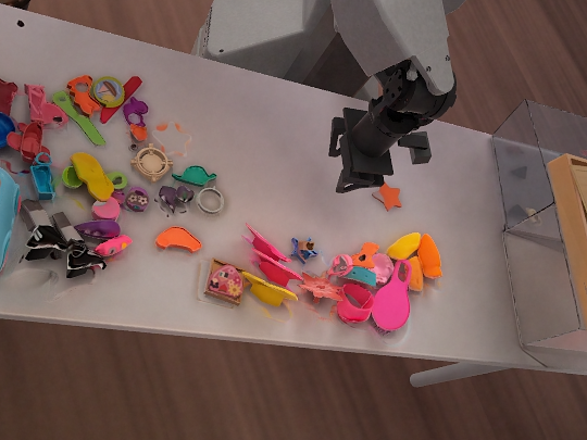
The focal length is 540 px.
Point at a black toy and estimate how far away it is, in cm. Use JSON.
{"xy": [38, 222], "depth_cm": 72.2}
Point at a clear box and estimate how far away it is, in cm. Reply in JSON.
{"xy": [541, 235], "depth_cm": 95.9}
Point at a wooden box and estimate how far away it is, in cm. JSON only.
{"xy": [562, 196], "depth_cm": 92.6}
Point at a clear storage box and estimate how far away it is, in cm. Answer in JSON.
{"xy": [520, 150], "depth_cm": 103.7}
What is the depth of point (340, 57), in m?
1.079
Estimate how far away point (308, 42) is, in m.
1.184
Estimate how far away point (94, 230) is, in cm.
74.3
